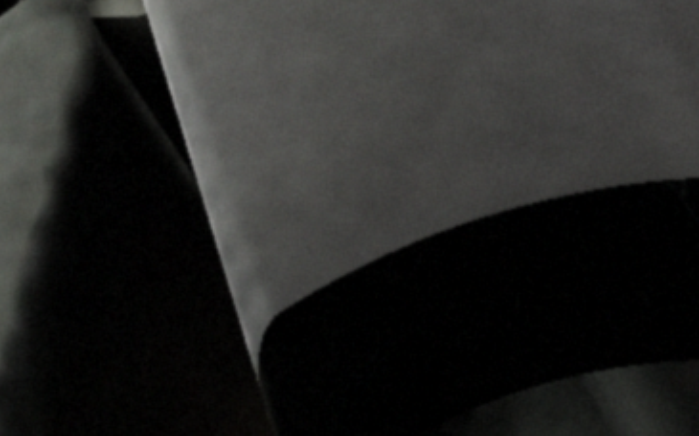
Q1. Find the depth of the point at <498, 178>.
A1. Approx. 1.8 centimeters

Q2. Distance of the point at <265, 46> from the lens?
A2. Approx. 2.2 centimeters

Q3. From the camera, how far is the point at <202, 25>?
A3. Approx. 2.3 centimeters

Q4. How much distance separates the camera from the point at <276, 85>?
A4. Approx. 2.1 centimeters

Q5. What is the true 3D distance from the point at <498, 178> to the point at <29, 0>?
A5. Approx. 1.5 centimeters

